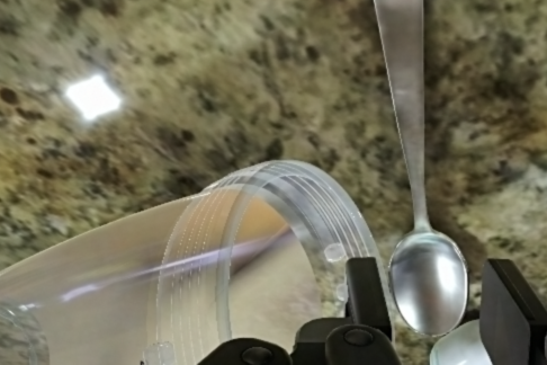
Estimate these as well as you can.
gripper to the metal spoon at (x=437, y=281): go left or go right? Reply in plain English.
Easy: right.

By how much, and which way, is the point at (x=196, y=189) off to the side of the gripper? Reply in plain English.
About 8 cm left.

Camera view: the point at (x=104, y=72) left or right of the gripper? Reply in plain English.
Left, I think.

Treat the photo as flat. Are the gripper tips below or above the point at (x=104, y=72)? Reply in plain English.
The gripper tips appear below the point at (x=104, y=72) in the photo.

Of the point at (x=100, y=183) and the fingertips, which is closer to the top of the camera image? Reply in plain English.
The point at (x=100, y=183) is nearer the top of the camera image than the fingertips.

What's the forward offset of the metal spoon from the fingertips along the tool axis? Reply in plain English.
The metal spoon is 10 cm ahead.

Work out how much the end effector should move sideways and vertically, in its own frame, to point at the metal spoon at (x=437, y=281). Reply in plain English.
It's 2 cm right and 4 cm down in the gripper's frame.

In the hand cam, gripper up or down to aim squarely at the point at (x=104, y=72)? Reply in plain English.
Nudge it up.

